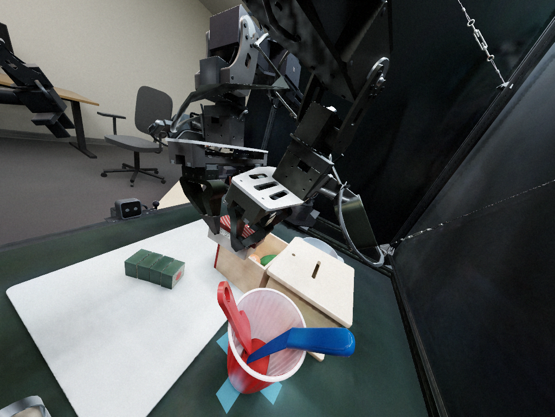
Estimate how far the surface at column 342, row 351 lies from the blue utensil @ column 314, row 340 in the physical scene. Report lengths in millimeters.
around 35mm
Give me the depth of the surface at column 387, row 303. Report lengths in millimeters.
around 455mm
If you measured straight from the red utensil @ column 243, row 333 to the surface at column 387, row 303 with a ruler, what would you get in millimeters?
around 448mm
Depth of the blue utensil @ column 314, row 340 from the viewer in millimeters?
around 177mm
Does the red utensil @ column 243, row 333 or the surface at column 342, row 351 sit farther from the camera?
the red utensil @ column 243, row 333
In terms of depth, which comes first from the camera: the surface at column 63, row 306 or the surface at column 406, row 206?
the surface at column 63, row 306
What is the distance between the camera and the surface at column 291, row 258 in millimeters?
around 326mm
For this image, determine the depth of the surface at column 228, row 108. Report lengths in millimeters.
around 193mm
